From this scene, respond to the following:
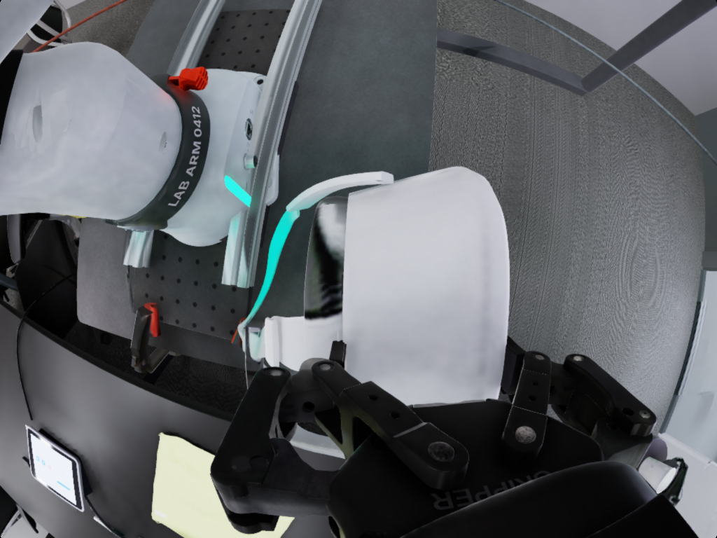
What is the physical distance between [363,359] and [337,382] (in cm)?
4.2

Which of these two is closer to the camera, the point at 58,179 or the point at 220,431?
the point at 58,179

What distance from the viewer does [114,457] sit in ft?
1.573

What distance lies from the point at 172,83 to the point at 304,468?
0.280 meters

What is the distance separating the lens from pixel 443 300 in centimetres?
12.9

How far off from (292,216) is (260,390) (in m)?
0.158

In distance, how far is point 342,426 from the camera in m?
0.091

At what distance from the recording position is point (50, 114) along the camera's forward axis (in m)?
0.083

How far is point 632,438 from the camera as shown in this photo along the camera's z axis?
6.1 cm

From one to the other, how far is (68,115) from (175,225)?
16.0 centimetres

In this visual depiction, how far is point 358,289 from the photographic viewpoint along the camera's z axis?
0.143 metres

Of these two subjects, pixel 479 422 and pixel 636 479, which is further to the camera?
pixel 479 422

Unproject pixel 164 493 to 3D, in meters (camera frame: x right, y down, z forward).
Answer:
(-0.450, 0.521, 0.480)

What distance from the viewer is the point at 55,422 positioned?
1.562ft

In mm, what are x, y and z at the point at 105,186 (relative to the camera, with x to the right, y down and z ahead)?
(-146, -48, 131)

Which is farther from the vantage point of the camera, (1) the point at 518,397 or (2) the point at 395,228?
(2) the point at 395,228

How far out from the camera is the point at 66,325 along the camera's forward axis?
785 mm
